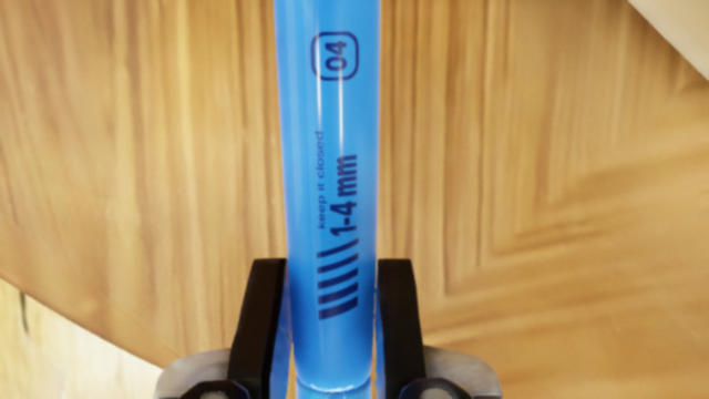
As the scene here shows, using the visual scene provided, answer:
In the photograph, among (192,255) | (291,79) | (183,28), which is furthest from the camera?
(192,255)

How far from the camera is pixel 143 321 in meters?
0.254

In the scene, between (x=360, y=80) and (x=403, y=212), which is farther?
(x=403, y=212)

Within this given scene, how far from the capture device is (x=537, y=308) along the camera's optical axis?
0.825 feet

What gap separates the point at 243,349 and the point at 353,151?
0.127 ft

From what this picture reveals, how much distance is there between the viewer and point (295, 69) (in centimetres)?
13.1

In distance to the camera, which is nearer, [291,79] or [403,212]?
[291,79]

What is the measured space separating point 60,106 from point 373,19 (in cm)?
13.5

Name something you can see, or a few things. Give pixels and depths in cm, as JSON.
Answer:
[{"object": "blue cylinder", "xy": [328, 130], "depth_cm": 13.3}]

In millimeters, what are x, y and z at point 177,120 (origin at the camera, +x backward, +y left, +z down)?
(-232, 53, -24)

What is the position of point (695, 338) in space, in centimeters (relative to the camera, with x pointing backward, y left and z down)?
(-25.5, -11.2, 4.6)

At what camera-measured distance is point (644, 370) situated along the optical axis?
258mm

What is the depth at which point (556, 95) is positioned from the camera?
0.229 m

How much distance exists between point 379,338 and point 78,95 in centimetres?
13.9

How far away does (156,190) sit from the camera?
239mm

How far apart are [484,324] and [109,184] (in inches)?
5.01

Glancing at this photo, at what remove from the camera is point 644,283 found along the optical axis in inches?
9.78

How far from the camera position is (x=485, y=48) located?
22.5 cm
